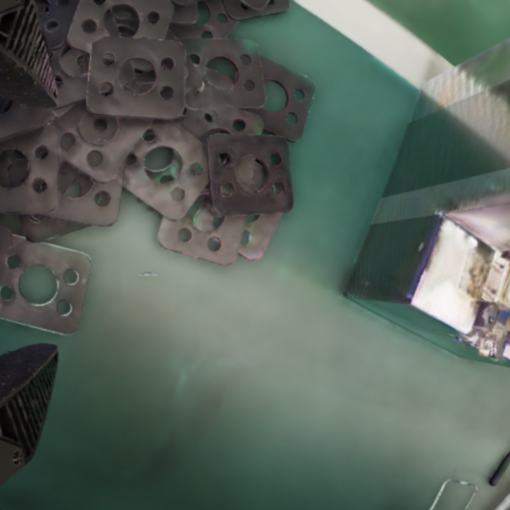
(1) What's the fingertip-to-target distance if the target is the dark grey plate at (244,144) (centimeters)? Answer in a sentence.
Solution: Measured at the fingertips, my distance to the dark grey plate at (244,144) is 14.2 centimeters.
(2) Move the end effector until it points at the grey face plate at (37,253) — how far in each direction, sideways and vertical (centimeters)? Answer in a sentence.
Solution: You point straight at the grey face plate at (37,253) after moving 5.1 centimeters left and 1.7 centimeters down.
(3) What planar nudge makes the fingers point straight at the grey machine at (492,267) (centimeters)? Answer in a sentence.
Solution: Lining the jaws up with the grey machine requires a translation of 22.6 centimeters right and 2.7 centimeters down.
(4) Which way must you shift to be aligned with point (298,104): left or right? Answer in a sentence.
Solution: For alignment with point (298,104), the direction of travel is right.
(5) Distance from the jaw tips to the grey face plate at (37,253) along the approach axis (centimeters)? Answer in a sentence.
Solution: The approach-axis offset between the TCP and the grey face plate at (37,253) is 6.9 centimeters.
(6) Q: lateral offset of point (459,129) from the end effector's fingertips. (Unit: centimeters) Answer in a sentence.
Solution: Taken left-right from the claw, point (459,129) is located 21.1 centimeters right.
